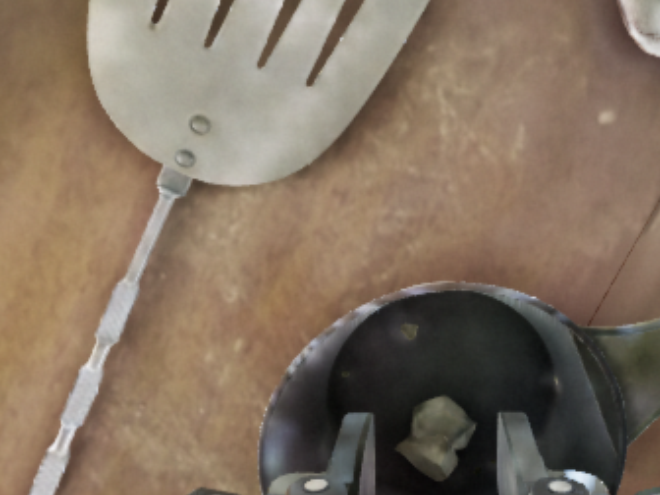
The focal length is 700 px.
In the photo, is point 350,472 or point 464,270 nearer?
point 350,472

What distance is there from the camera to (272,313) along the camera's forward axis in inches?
8.07

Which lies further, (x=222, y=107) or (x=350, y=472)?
(x=222, y=107)

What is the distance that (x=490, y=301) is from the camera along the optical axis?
192 millimetres

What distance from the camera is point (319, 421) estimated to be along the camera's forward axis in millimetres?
198

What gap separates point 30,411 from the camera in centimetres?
22.0

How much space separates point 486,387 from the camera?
197 millimetres

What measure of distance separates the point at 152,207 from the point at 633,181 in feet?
0.439

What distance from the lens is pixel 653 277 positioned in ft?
0.616

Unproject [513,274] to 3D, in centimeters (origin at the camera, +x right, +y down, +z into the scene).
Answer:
(5.2, 0.8, 19.3)

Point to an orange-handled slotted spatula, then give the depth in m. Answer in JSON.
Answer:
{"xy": [152, 75], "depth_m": 0.182}

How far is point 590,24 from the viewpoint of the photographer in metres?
0.179

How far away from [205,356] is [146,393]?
2.1cm

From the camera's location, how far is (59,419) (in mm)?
219

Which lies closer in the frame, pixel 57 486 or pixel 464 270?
pixel 464 270

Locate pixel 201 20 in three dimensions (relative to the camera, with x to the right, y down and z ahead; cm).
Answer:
(-3.0, -5.4, 17.4)

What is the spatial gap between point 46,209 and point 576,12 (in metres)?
0.155

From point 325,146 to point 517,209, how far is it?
0.056 meters

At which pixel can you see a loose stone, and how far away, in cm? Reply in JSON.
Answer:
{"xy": [444, 419], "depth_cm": 19.0}
